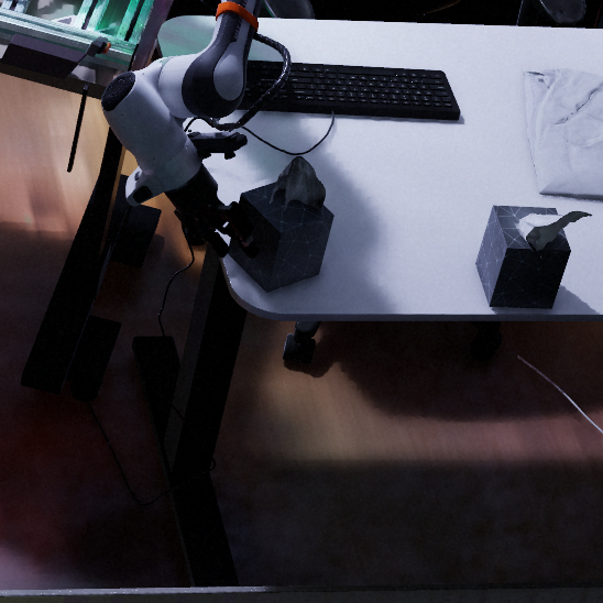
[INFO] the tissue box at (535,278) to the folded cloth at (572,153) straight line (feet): 1.4
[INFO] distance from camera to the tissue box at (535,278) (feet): 15.0
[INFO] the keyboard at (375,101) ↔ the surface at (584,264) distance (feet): 1.6
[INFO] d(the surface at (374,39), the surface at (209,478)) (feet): 2.8
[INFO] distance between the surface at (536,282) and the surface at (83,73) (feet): 2.9
